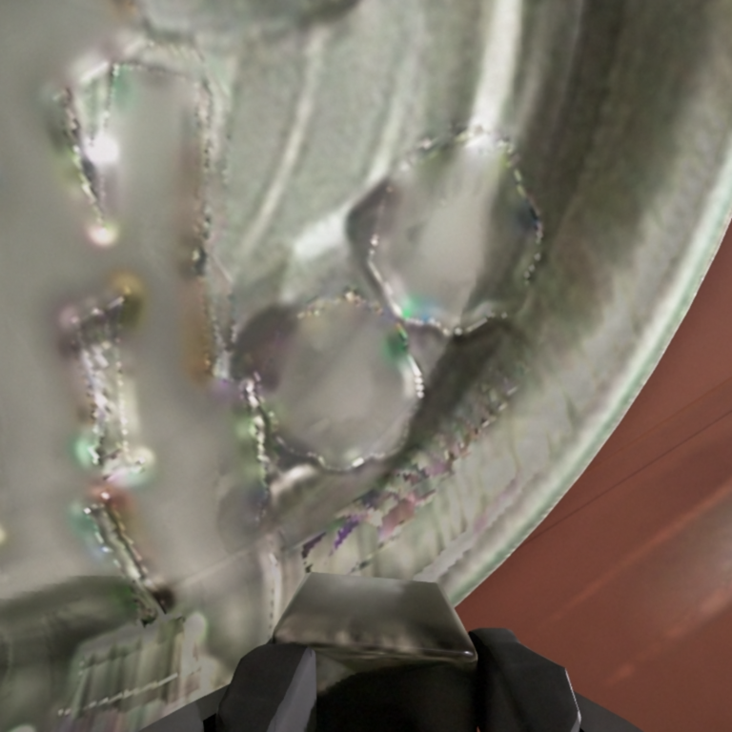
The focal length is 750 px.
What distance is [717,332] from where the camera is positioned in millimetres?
131

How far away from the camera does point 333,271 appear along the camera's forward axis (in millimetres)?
124

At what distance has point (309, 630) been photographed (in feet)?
0.273

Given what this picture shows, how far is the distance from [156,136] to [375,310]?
4.4cm

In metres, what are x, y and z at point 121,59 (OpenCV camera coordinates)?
(-0.037, -0.047, 0.114)

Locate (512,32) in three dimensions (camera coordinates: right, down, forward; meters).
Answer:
(0.022, -0.051, 0.114)

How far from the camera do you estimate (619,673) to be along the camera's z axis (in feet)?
0.498

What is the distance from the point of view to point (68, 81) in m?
0.114

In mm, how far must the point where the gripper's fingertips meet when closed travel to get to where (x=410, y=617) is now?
13

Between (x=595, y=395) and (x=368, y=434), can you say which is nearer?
(x=595, y=395)

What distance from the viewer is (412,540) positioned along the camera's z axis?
123 millimetres

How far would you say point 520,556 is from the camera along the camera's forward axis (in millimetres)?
143

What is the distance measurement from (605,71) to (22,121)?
3.56 inches

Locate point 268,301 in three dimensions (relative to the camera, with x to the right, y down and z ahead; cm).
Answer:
(-1.6, -1.1, 12.5)

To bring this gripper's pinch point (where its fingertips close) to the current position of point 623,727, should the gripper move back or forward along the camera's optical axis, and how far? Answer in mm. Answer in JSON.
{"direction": "back", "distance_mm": 24}

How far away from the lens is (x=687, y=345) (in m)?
0.132

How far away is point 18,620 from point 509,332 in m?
0.106

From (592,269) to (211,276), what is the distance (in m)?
0.061

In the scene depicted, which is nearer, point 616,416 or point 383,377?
point 616,416

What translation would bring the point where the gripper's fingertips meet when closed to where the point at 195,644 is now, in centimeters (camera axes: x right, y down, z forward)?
(-3.2, 1.0, 4.1)

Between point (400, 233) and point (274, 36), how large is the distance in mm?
36

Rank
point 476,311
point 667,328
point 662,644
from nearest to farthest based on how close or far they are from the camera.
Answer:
1. point 667,328
2. point 476,311
3. point 662,644

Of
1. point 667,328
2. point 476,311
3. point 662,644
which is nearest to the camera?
point 667,328

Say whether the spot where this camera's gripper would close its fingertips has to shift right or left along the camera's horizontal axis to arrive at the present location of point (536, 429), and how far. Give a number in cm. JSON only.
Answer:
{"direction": "right", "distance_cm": 2.5}

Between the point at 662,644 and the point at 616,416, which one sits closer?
the point at 616,416

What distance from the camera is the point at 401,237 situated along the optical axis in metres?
0.123

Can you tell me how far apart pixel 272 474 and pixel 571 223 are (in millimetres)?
67
